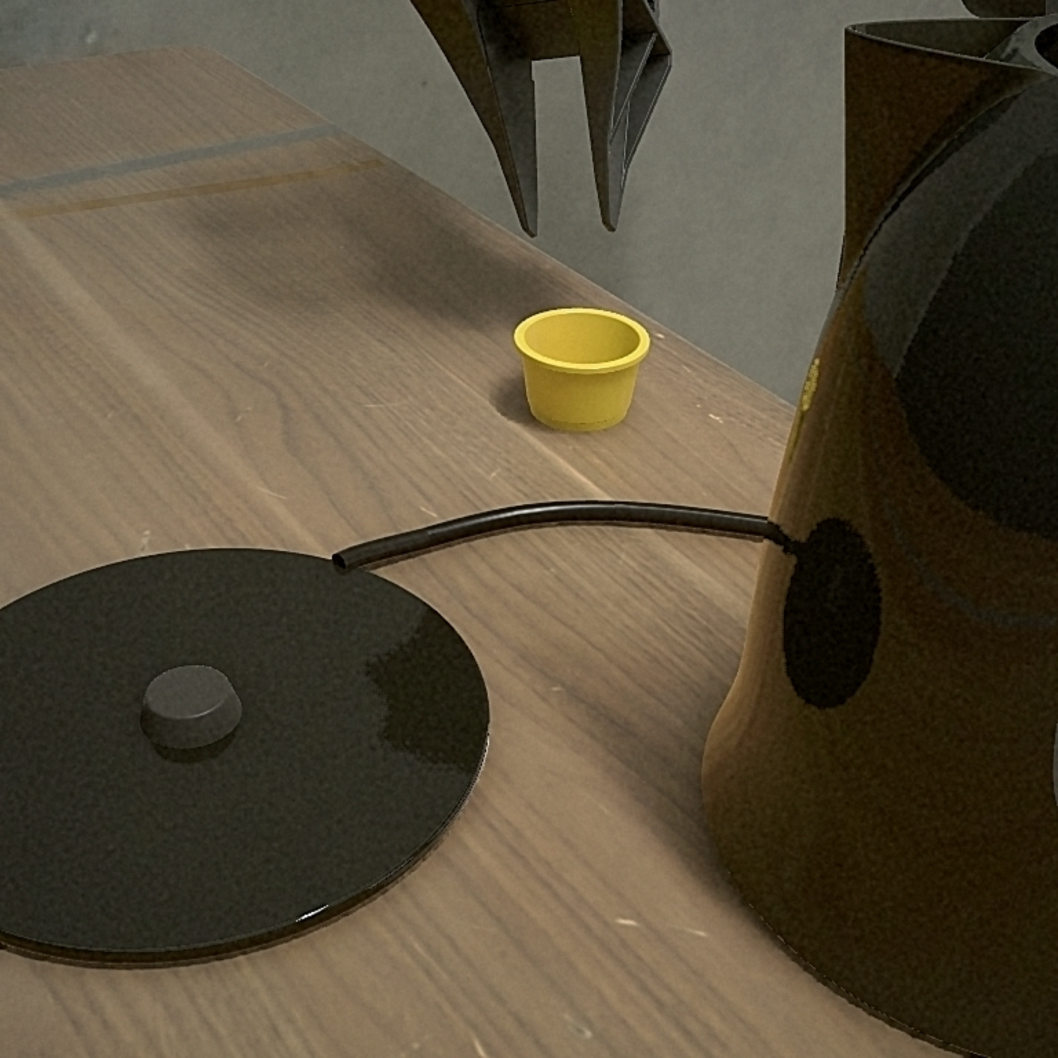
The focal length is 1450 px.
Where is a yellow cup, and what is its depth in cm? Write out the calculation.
Pixel: (557, 349)
Endpoints: (523, 369), (637, 369)
Span in the image = 637 - 523 = 114 px
Actual span ≈ 4.6 cm
Distance from the camera = focal length * actual span / span in the image = 1450 * 4.6 / 114 = 58.5 cm
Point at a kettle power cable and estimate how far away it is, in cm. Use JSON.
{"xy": [387, 550], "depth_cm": 49.9}
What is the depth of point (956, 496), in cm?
29.2
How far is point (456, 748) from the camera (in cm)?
41.7
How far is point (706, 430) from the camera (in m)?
0.59
